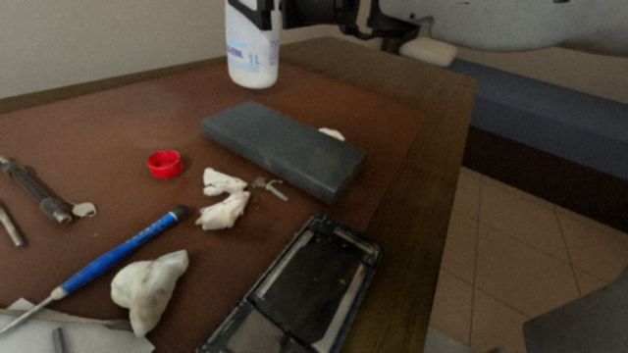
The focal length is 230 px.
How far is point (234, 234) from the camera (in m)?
0.21
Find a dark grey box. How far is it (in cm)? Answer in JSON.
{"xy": [252, 139], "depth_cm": 28.1}
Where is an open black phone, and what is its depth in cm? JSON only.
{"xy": [339, 262], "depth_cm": 19.7}
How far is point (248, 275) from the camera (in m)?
0.19
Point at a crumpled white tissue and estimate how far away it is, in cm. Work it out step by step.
Position in the image: (137, 281)
Edge pixels: (119, 271), (169, 298)
Size in pixels = sqrt((169 - 119)^2 + (298 - 271)^2) = 57 px
Real size: about 3.8 cm
Distance from the camera = focal length * real size / size in pixels = 230 * 3.8 / 57 = 15.3 cm
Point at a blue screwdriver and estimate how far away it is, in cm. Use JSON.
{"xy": [87, 276], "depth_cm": 16.2}
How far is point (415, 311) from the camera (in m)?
0.19
